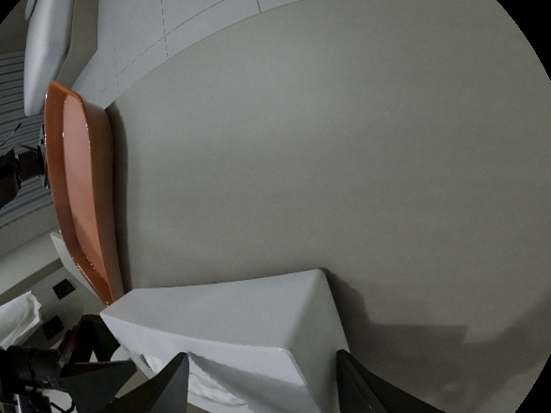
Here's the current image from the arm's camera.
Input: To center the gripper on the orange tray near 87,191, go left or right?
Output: left
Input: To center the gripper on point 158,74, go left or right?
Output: left
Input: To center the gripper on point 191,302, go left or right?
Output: left
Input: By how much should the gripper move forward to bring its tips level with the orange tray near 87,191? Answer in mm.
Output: ~140 mm
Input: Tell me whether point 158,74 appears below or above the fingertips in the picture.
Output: above
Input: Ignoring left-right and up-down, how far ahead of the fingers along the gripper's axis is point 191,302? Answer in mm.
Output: ~40 mm
